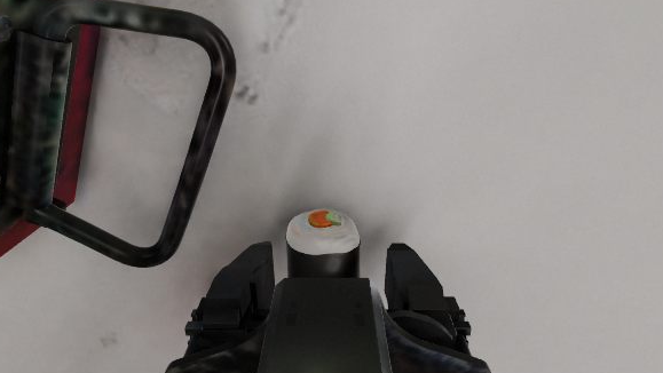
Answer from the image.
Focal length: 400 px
(1) For the point at (105, 285) and the point at (465, 68), which is farther from the camera?
Solution: point at (105, 285)
(2) For the point at (531, 227) and the point at (276, 45), which is farther from the camera?
Solution: point at (531, 227)
(3) For the point at (462, 232) and the point at (587, 46), which is farther from the camera?
Solution: point at (462, 232)
(4) Please report the distance between the lens and the point at (661, 165). Measure in inches.
Solution: 7.7
(5) Checking: how far is the point at (462, 232) from the point at (276, 45) in inches?
Solution: 5.1
(6) How far are the point at (587, 46) and the point at (661, 165) from each other in inches?
Solution: 2.9
